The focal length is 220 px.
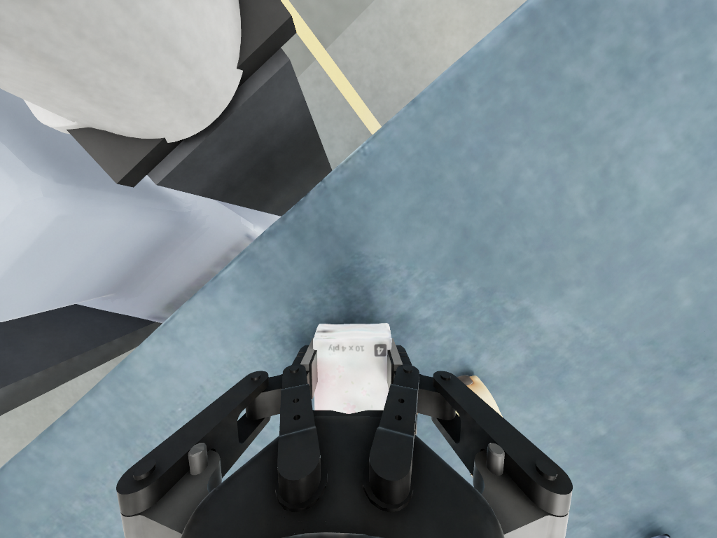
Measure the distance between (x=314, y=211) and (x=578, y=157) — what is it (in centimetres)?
20.9

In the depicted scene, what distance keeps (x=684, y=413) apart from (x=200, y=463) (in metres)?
0.39

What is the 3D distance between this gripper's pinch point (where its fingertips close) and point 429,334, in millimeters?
73

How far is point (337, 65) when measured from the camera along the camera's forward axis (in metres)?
0.83

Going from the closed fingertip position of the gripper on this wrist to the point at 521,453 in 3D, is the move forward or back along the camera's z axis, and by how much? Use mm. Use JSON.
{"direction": "back", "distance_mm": 87}

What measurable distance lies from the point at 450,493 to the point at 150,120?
24.0 cm

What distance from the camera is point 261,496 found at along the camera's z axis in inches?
2.41

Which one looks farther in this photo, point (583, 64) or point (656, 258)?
point (656, 258)

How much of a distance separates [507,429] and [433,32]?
48.03 inches

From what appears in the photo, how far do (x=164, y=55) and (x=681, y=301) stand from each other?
41.2 centimetres

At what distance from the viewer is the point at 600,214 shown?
175mm

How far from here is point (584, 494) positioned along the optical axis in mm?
216

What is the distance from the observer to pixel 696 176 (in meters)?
0.17

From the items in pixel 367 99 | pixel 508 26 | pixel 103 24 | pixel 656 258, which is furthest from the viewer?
pixel 367 99

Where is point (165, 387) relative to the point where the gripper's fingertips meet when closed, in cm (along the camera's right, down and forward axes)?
(-16.9, 4.4, 3.6)

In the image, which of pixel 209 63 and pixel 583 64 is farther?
pixel 583 64

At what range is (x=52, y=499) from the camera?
213 mm

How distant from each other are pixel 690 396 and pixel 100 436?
0.55 m

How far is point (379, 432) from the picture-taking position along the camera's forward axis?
7.2 centimetres

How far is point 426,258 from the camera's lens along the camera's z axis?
180 millimetres

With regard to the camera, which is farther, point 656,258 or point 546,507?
point 656,258

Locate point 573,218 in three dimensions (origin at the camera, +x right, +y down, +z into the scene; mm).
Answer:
(173, -41, 175)

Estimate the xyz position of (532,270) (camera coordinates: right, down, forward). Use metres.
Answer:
(0.145, 0.001, 0.182)

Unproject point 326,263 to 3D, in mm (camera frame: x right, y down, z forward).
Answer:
(-26, -5, 180)

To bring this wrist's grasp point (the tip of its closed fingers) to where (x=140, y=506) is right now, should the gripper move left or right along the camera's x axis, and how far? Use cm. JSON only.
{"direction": "left", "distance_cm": 5.8}

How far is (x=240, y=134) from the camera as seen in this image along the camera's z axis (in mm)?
187

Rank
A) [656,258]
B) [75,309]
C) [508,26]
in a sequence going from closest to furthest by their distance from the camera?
[508,26] < [656,258] < [75,309]
